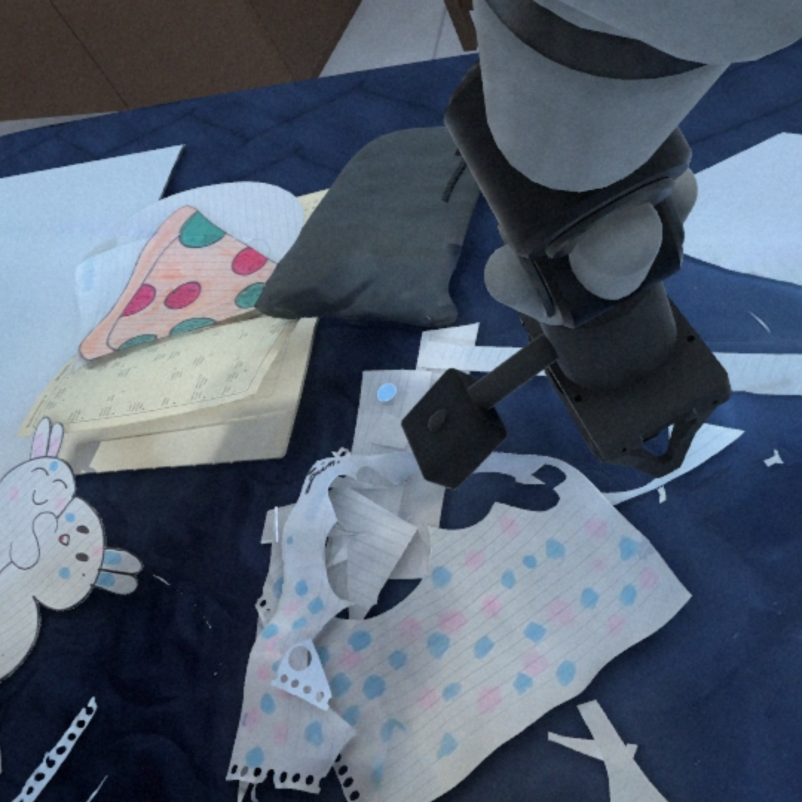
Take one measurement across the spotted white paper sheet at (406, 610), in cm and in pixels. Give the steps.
Real size ≈ 25.4 cm
Edge pixels: (233, 751), (578, 471)
Apparent size = √((578 - 233)² + (751 - 471)²) = 444 px
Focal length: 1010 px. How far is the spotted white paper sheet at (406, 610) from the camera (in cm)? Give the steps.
Depth = focal length × real size / apparent size = 1010 × 25.4 / 444 = 57.8 cm
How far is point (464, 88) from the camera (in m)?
0.314
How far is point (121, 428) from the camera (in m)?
0.775
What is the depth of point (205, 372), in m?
0.721
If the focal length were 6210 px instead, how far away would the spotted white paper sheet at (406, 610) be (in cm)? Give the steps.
Depth = focal length × real size / apparent size = 6210 × 25.4 / 444 = 355.3 cm
